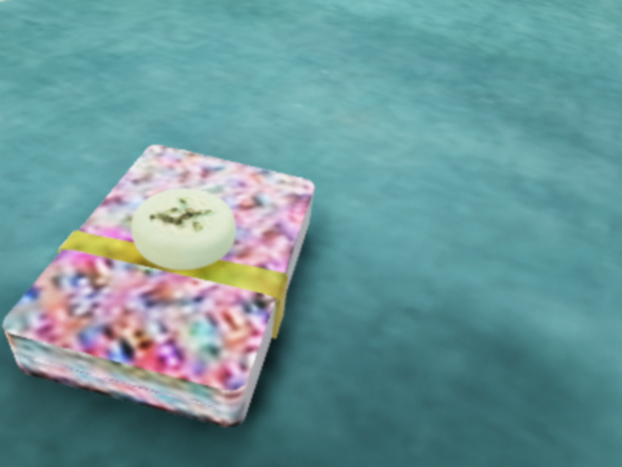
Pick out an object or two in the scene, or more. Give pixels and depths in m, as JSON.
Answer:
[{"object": "pink patterned card pack", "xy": [71, 321], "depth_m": 0.128}]

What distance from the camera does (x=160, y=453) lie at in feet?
0.401

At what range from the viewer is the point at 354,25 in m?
0.343

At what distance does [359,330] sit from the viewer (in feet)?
0.509

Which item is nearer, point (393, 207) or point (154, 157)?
point (154, 157)

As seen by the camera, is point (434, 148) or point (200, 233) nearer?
point (200, 233)

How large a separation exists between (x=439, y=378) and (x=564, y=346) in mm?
44

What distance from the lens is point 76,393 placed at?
0.431ft

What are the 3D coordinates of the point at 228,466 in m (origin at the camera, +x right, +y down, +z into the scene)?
(-0.018, 0.052, 0.121)

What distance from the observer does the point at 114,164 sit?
20.3cm

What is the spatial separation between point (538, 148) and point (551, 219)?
0.057 m

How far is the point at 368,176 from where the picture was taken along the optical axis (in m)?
0.217

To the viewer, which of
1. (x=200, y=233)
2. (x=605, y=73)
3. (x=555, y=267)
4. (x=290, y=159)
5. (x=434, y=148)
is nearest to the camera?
(x=200, y=233)

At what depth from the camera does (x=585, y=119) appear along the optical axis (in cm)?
28.4

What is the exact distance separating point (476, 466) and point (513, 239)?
0.310ft

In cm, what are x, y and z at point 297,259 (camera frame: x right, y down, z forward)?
(-0.4, 0.8, 17.5)

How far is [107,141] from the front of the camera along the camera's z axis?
21.3cm

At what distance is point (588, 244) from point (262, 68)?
174 millimetres
